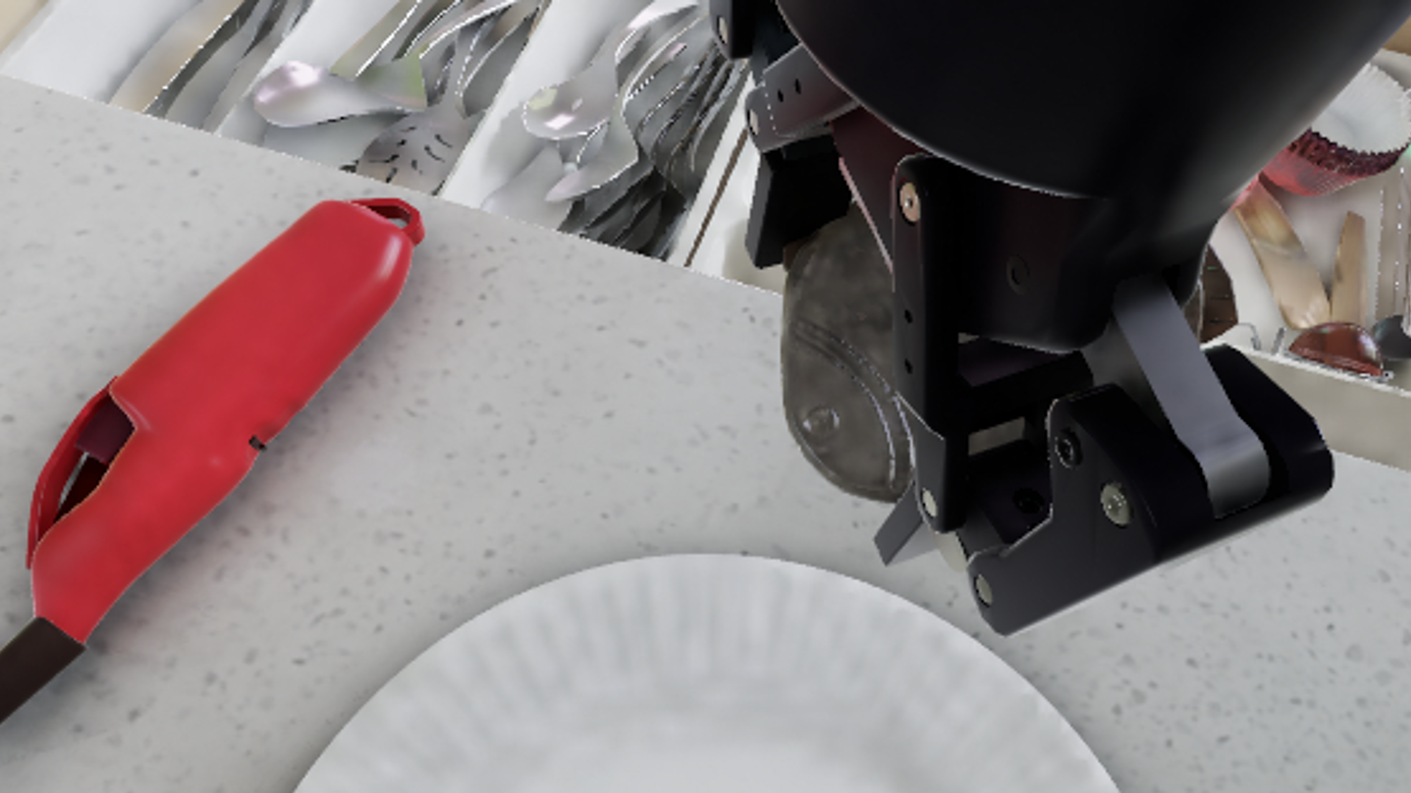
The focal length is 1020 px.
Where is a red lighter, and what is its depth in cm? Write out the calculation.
Location: (212, 390)
Endpoints: (109, 384), (228, 494)
Size in the image = √((228 - 109)² + (494 - 384)²) = 162 px
Actual size ≈ 4.4 cm
Depth = focal length × actual size / size in the image = 1020 × 4.4 / 162 = 27.7 cm
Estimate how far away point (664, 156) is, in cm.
56.6
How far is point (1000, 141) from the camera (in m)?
0.103
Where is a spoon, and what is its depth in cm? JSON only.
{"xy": [547, 102], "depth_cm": 53.6}
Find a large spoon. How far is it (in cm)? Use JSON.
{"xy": [359, 49], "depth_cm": 53.4}
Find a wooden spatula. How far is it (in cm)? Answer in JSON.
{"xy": [1353, 288], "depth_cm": 54.1}
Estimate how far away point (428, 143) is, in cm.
52.2
